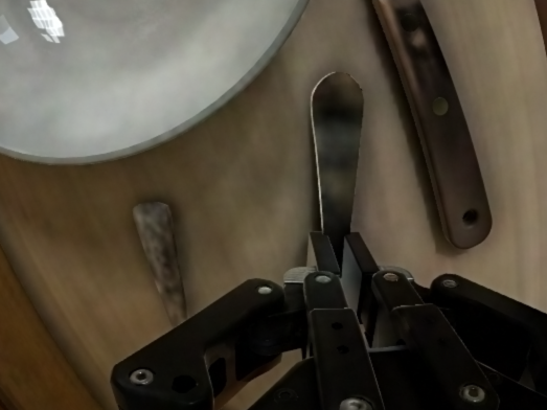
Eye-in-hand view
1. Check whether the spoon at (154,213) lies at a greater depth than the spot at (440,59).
Yep
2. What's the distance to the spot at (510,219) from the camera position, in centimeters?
~17.6 cm
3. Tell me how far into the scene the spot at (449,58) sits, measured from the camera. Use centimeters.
~15.1 cm
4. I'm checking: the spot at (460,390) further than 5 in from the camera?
Nope
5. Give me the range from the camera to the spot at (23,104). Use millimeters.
~115 mm
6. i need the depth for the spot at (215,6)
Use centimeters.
~12.5 cm
